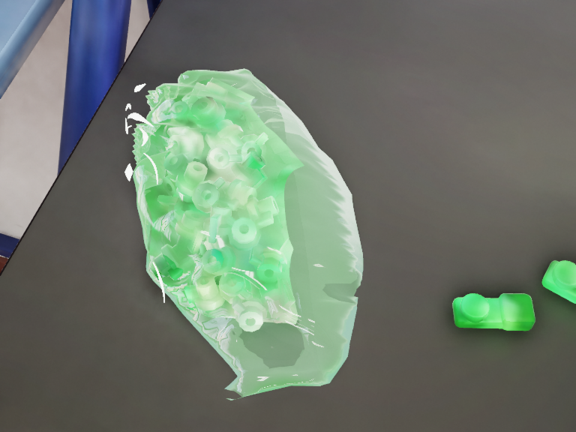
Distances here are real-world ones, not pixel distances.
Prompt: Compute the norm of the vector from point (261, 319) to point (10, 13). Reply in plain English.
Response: Roughly 9.1 inches.

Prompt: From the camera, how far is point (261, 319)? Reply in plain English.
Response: That's 15.2 inches.

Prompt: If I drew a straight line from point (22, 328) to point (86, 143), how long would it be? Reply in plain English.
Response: approx 3.9 inches

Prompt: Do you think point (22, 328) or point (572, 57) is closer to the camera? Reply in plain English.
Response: Point (22, 328) is in front.

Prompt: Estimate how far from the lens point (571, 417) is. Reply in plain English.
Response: 14.8 inches, roughly.

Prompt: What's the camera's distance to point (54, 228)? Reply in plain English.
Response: Roughly 16.6 inches from the viewpoint.

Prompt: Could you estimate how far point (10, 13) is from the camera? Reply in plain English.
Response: Close to 19.5 inches.

